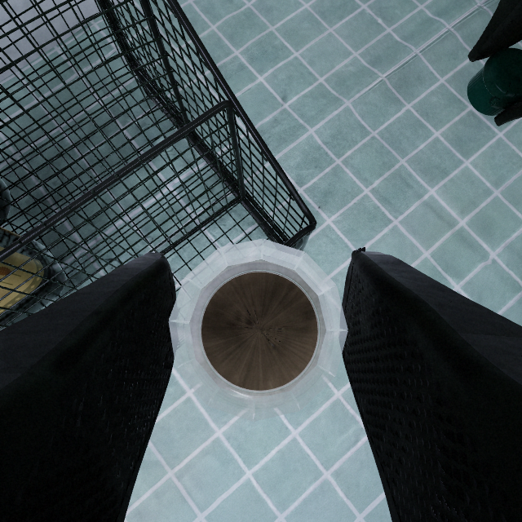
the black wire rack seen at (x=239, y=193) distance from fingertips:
0.22 meters
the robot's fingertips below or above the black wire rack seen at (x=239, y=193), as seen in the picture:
below
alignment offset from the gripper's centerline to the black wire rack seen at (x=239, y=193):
0.02 meters to the left / 0.04 meters down
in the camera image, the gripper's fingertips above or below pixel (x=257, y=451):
above
